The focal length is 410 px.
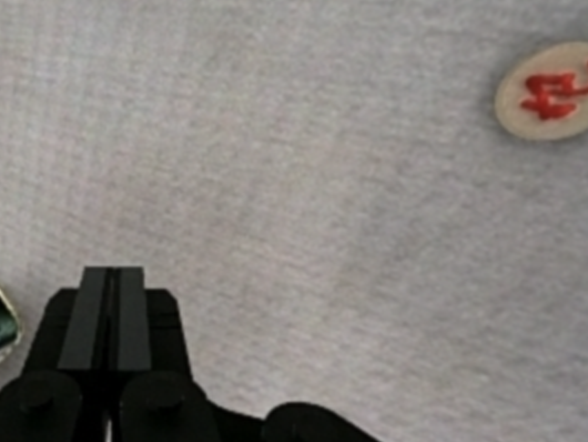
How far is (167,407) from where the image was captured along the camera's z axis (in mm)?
48

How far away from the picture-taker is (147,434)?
4.5 centimetres

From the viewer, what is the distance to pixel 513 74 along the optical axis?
149 millimetres

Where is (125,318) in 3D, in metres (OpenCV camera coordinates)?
(-0.031, 0.018, 0.067)

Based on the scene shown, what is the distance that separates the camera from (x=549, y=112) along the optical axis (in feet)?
0.488

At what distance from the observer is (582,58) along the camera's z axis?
0.146m

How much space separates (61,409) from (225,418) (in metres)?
0.024

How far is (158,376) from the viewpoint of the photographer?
0.055 m

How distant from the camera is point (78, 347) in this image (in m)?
0.057

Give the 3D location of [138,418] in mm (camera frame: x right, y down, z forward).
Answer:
(-20, 26, 47)

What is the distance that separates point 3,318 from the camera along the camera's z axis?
195 mm

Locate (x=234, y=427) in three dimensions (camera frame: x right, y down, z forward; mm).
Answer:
(-9, 30, 56)

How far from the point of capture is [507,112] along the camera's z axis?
0.150 m
